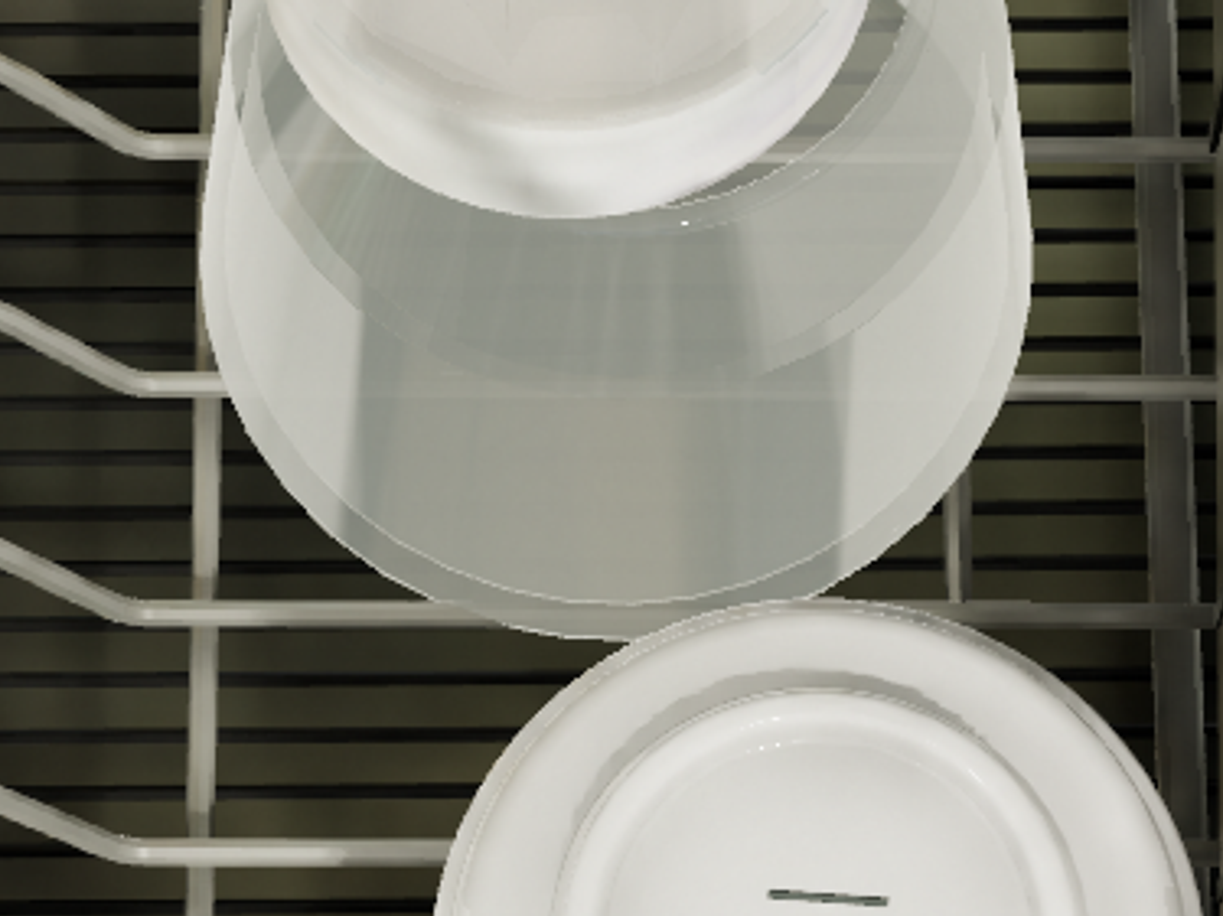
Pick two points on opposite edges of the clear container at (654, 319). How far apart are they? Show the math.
Actual size ≈ 9.3 cm
Opposite edges: (206, 319), (1027, 319)
Size in pixels = 1027 - 206 = 821 px
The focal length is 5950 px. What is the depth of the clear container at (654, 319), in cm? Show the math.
Depth = focal length × actual size / size in pixels = 5950 × 9.3 / 821 = 67.4 cm
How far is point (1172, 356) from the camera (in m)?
0.754
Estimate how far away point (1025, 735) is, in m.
0.596
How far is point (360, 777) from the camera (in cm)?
74.6
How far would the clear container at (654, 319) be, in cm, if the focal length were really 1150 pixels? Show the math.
Depth = focal length × actual size / size in pixels = 1150 × 9.3 / 821 = 13.0 cm
